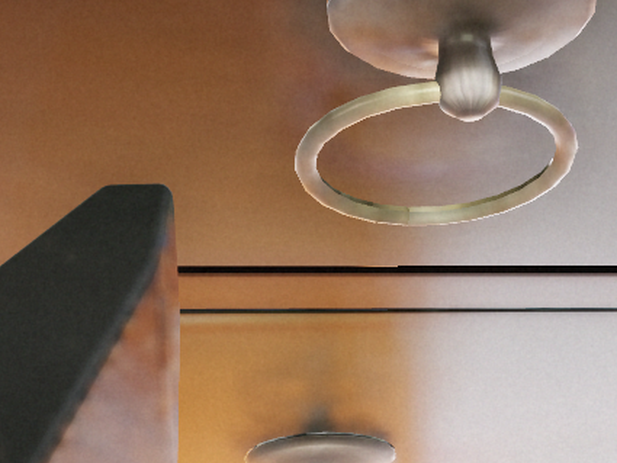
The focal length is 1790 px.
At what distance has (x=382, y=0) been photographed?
10.7cm

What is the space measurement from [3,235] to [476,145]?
38mm

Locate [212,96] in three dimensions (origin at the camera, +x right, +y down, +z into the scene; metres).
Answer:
(-0.006, -0.009, 0.121)

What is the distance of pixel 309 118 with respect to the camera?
12.4 cm

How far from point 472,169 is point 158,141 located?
2.4 cm

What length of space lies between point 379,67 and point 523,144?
0.02 m

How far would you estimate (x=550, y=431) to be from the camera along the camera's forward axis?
195mm

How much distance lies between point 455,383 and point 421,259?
0.03 m

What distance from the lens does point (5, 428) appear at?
0.07 m

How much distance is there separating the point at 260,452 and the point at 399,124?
7.7cm

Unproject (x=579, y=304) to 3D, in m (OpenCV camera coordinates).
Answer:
(0.024, 0.006, 0.159)

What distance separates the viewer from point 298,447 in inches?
7.59

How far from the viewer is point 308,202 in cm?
13.7

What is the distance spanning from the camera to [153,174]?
0.13 m

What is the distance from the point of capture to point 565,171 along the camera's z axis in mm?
117

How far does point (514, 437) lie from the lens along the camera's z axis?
196 millimetres

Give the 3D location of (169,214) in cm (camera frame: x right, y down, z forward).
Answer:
(-0.8, -0.1, 10.2)
